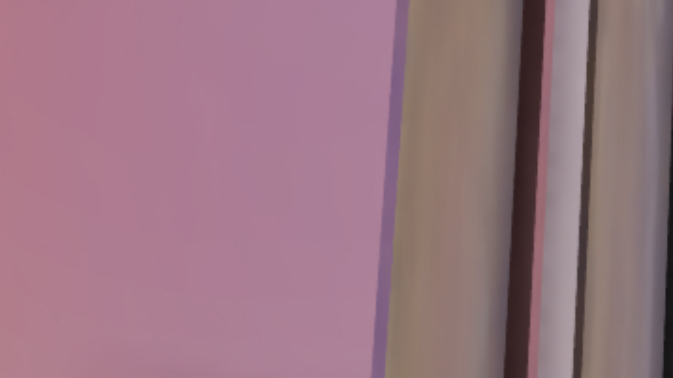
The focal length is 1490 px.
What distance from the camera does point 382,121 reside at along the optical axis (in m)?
0.124

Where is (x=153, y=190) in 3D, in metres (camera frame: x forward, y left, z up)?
(0.137, 0.017, 0.000)

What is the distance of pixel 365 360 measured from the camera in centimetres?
12.0

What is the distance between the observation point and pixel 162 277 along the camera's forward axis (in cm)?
13.4

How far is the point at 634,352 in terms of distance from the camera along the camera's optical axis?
0.160 metres

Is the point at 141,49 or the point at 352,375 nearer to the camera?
the point at 352,375

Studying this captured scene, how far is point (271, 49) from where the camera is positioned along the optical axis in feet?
0.433

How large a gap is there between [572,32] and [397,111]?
31mm

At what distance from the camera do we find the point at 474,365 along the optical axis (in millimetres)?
139

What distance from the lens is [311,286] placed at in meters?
0.125

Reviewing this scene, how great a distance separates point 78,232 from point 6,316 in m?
0.012

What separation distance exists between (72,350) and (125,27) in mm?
31

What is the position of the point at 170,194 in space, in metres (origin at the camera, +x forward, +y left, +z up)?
(0.136, 0.015, -0.001)

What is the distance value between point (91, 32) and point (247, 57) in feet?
0.067

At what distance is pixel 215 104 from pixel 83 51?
0.019 m

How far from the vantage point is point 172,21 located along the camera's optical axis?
0.140 metres

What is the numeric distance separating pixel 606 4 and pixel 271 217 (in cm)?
4.9

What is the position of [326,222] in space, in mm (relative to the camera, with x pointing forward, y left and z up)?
(125, 1, -3)

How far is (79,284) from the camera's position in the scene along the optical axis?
0.140 m
